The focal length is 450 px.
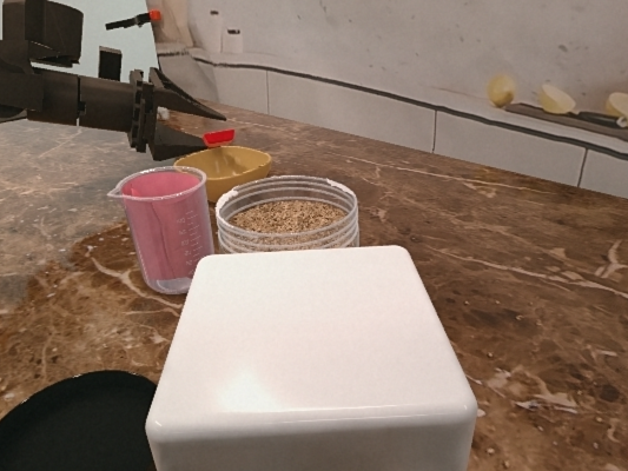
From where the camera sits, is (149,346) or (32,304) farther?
(32,304)

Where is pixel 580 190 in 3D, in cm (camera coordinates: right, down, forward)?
(28.6, -4.9, 48.1)

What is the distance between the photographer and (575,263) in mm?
358

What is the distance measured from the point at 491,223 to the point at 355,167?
0.643 ft

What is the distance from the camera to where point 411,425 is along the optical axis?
75 mm

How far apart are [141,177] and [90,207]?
18.5cm

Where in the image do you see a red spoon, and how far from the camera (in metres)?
(229, 134), 0.439 metres

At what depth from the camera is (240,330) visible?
0.094 m

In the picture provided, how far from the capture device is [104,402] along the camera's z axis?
0.805 feet

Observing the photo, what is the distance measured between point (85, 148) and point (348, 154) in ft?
1.278

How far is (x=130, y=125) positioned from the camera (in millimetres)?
520

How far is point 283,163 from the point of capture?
58.5 centimetres

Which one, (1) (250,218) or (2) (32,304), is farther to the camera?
(2) (32,304)

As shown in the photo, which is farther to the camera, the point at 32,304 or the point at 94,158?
the point at 94,158

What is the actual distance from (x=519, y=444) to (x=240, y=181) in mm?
328

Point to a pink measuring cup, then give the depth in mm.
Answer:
(166, 233), 306 mm

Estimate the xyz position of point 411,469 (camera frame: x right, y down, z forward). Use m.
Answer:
(0.017, 0.042, 0.080)

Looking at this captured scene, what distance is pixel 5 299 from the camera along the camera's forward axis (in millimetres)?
338

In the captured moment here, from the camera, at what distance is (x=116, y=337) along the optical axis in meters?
0.297
